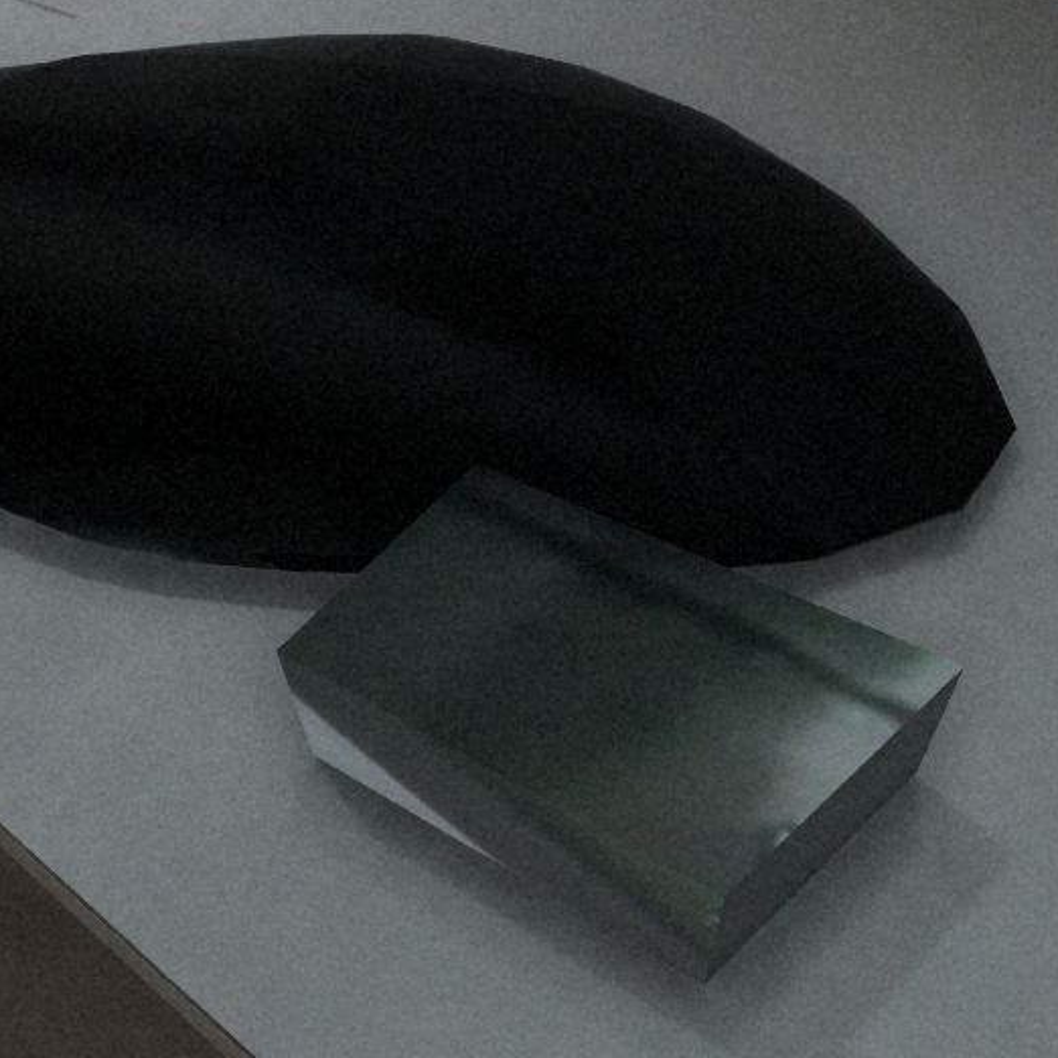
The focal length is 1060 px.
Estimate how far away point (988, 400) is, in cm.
18.0
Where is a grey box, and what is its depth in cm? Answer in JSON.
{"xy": [647, 750], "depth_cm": 11.8}
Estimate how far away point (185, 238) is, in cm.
20.0
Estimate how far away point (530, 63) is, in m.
0.262
